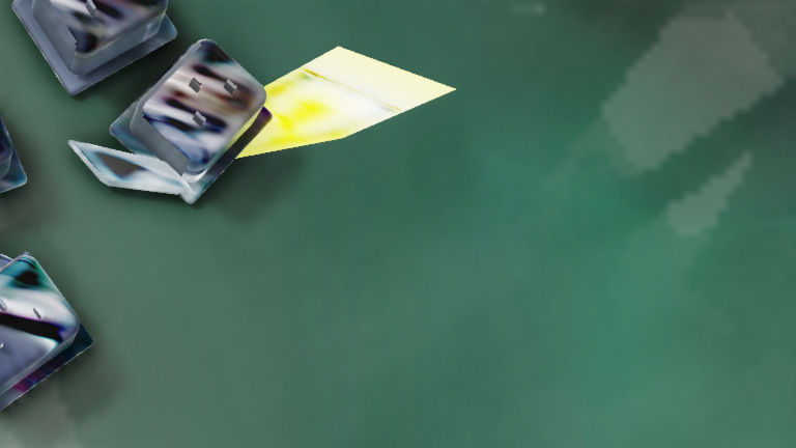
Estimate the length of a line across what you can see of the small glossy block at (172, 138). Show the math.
Physical size ≈ 6.3 cm
Opposite edges: (112, 186), (252, 76)
Apparent size = √((252 − 112)² + (186 − 76)²) = 178 px
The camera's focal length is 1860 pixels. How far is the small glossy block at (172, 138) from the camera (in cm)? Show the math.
Depth = focal length × physical size ÷ apparent size = 1860 × 6.3 ÷ 178 = 65.8 cm
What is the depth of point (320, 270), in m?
0.673
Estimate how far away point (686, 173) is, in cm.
71.7
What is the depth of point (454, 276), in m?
0.685
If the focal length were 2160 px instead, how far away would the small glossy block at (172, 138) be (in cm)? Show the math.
Depth = focal length × physical size ÷ apparent size = 2160 × 6.3 ÷ 178 = 76.4 cm
